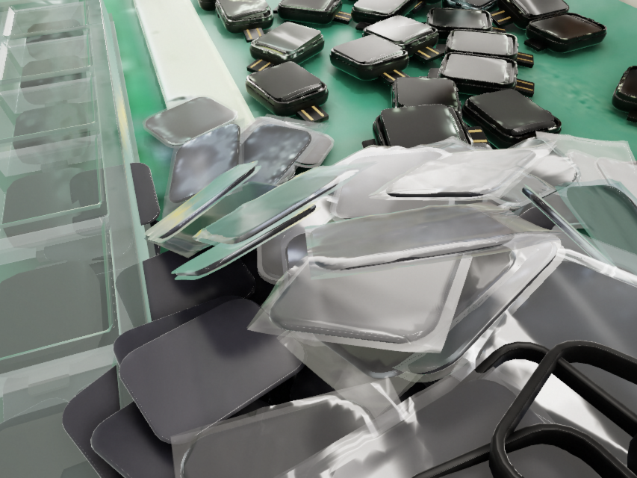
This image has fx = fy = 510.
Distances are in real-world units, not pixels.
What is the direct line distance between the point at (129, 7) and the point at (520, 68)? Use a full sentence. The 3D distance between the point at (129, 7) and the point at (520, 68) comes to 29.5 cm.
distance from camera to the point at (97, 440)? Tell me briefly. The depth of the point at (97, 440) is 11.4 cm.
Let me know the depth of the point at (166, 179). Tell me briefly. The point at (166, 179) sits 24.0 cm from the camera.
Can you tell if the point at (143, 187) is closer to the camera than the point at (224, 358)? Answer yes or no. No.
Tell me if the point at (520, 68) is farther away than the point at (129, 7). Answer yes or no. No.
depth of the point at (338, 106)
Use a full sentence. In camera coordinates, the point at (338, 106) has a depth of 28.1 cm.
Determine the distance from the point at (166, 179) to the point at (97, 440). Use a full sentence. The distance of the point at (166, 179) from the point at (97, 440) is about 14.7 cm.
